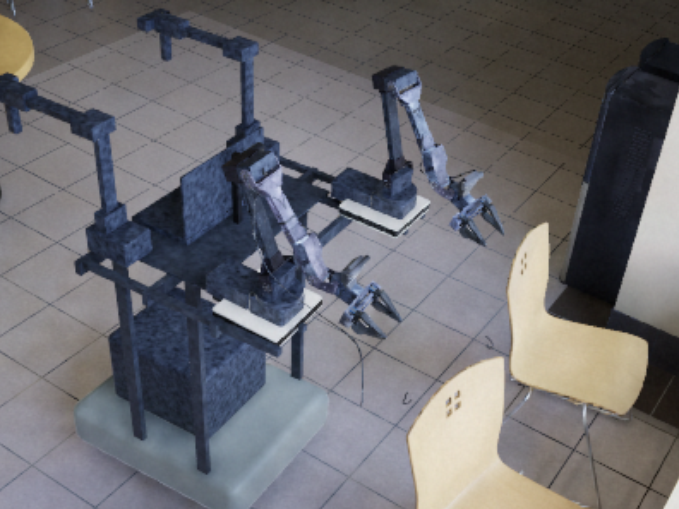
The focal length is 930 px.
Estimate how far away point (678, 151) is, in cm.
333.2
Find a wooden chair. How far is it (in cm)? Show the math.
Pixel: (619, 379)
Edge pixels: (509, 366), (646, 371)
Span in the image = sqrt((646 - 509)^2 + (371 - 366)^2) = 137 px
Physical span: about 48.7 cm
Depth = focal length * physical span / span in the image = 930 * 48.7 / 137 = 330.6 cm
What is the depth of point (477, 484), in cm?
274.3
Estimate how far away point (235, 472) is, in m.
2.969
